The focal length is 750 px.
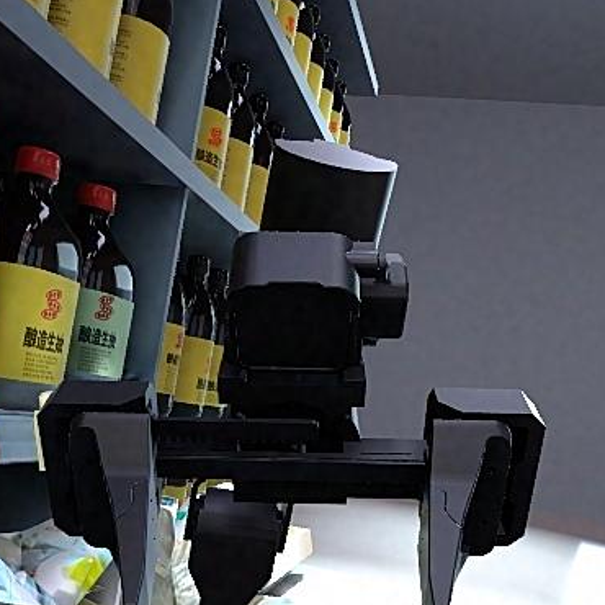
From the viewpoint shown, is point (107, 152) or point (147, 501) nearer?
point (147, 501)

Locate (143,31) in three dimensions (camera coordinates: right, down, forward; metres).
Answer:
(-0.208, -0.349, 0.998)

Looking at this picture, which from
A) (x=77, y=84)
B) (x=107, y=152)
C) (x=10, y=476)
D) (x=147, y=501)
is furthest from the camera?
(x=10, y=476)

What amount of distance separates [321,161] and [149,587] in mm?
185

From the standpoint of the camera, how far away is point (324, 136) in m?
1.775

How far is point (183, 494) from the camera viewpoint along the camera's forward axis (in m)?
1.554

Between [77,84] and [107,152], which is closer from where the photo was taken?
[77,84]

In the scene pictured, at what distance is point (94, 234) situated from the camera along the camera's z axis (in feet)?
3.234

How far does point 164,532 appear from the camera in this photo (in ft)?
3.312

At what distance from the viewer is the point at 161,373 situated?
1243 millimetres

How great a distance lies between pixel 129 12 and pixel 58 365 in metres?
0.467

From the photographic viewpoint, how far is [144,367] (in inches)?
40.29

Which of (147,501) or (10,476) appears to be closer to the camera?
(147,501)

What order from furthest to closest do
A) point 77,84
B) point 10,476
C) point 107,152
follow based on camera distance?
point 10,476 > point 107,152 > point 77,84

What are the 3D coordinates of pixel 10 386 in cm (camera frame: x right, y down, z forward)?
(-31.9, 9.3, 80.7)

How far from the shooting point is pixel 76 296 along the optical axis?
0.901 meters

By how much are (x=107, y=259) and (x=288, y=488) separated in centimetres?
72.6

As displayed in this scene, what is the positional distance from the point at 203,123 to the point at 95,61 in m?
0.385

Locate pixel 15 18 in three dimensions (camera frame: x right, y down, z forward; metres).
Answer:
(-0.247, -0.242, 0.660)

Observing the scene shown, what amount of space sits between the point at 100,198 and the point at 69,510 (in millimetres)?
768

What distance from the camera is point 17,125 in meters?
0.904

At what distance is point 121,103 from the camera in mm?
850
